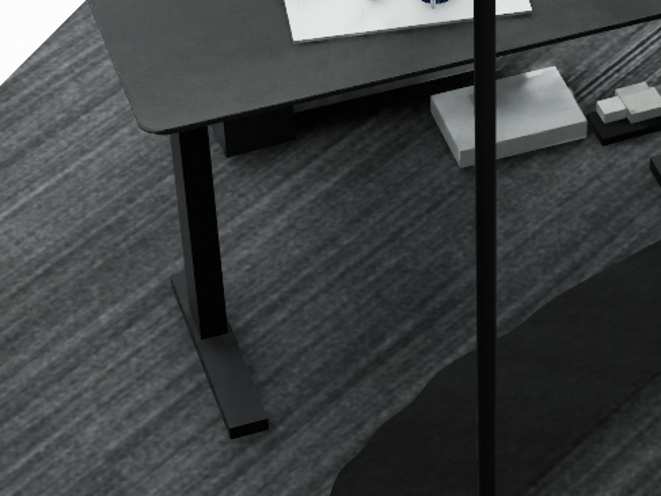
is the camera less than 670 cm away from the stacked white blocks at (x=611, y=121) Yes.
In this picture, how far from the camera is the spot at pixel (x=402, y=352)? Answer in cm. 485 cm.
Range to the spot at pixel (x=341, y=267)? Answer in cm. 502 cm.
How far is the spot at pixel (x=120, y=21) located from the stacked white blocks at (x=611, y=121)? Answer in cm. 124 cm.
